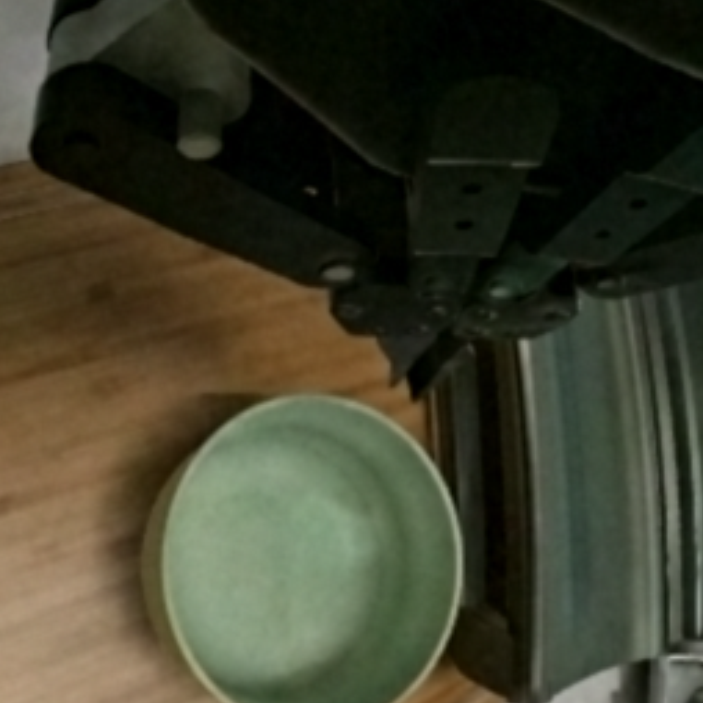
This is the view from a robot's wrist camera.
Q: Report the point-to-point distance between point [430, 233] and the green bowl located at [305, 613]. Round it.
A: 8 inches
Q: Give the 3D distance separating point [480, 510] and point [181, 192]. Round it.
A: 10 inches
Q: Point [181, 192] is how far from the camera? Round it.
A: 4 inches
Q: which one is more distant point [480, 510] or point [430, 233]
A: point [480, 510]
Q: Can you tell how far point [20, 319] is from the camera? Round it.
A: 10 inches
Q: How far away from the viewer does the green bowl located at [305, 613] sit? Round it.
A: 11 inches
